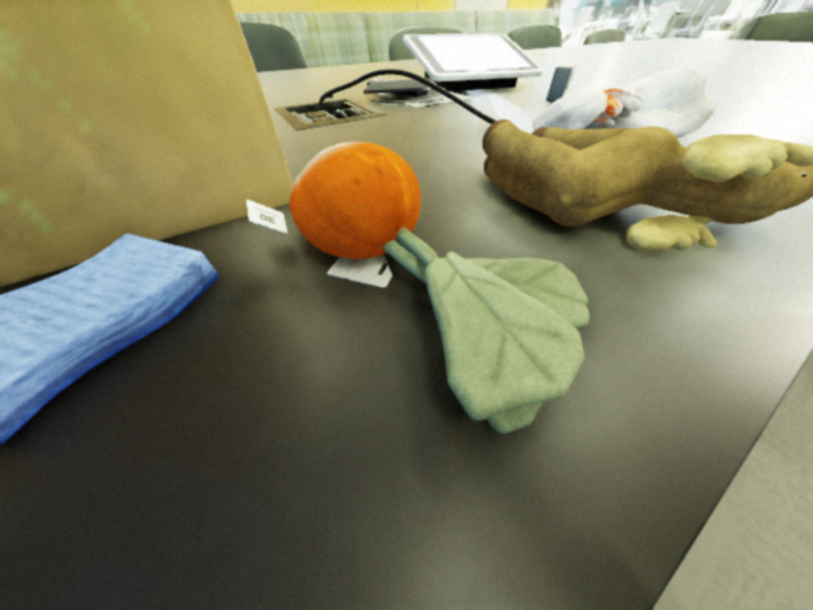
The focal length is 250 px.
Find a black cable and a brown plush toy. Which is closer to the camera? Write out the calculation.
Black cable: pixel (342, 88), depth: about 45.8 cm
Brown plush toy: pixel (546, 177), depth: about 18.2 cm
Depths: 18.2 < 45.8
Closer: brown plush toy
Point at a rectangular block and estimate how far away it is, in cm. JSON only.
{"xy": [557, 88], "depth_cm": 47.7}
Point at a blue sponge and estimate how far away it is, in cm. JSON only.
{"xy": [126, 301], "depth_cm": 12.7}
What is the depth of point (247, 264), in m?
0.18
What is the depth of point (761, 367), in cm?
12.3
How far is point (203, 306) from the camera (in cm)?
15.2
